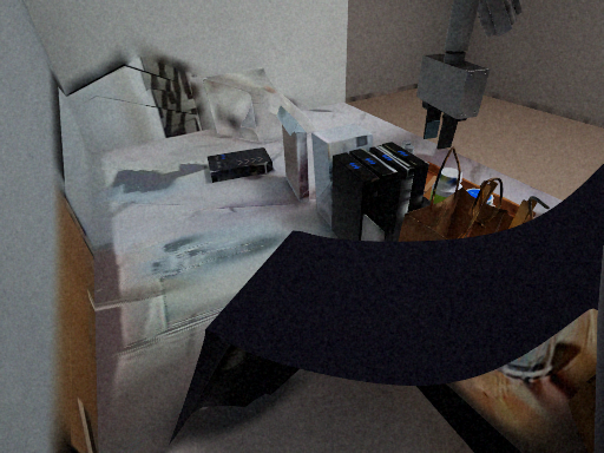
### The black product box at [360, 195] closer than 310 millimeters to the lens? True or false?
false

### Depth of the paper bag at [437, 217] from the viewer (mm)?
491

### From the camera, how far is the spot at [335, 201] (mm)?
631

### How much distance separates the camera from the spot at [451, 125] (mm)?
682

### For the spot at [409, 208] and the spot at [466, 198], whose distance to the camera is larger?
spot at [409, 208]

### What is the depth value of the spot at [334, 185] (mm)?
617

